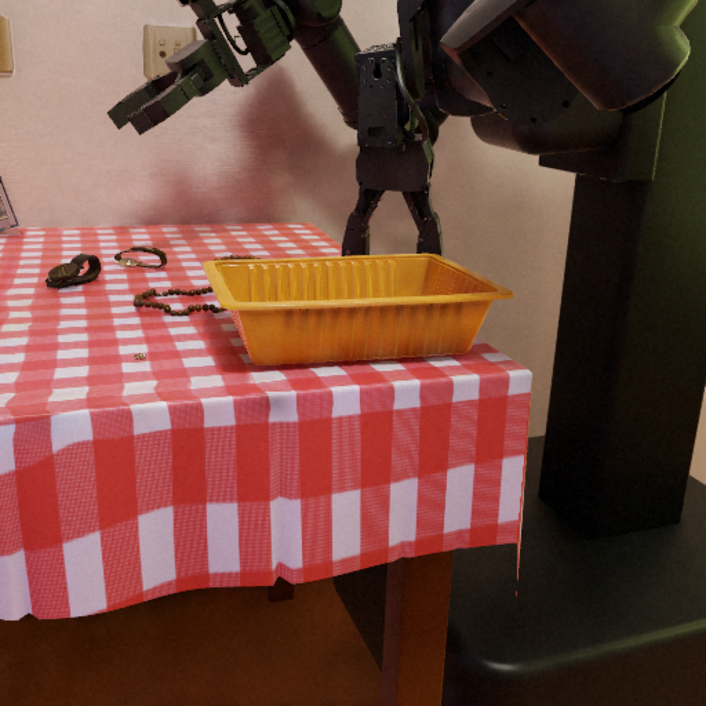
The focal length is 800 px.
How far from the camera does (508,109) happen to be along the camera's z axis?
2.125ft

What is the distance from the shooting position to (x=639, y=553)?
3.869ft

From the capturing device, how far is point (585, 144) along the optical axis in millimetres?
990

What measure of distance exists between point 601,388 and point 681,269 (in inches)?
7.72

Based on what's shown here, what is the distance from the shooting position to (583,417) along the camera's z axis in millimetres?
1191

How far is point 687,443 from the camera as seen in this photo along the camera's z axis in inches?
47.76

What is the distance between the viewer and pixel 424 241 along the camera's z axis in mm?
915

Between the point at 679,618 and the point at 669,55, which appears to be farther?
the point at 679,618

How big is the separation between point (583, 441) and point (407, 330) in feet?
1.95

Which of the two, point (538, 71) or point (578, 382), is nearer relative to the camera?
point (538, 71)

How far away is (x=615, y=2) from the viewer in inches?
21.02

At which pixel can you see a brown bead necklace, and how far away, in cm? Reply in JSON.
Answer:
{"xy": [192, 309], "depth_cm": 85.4}

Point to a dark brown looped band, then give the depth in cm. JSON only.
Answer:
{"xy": [130, 262], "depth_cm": 106.3}

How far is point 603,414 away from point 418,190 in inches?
18.76

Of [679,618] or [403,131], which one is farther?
[679,618]

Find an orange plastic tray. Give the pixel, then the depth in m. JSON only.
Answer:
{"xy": [360, 317], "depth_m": 0.686}

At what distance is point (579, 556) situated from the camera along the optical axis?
1168 mm

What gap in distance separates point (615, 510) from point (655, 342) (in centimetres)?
26.6

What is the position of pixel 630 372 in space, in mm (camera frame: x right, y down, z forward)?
(392, 28, 1131)

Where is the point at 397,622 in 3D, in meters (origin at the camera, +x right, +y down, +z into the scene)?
(0.045, 0.269, 0.801)
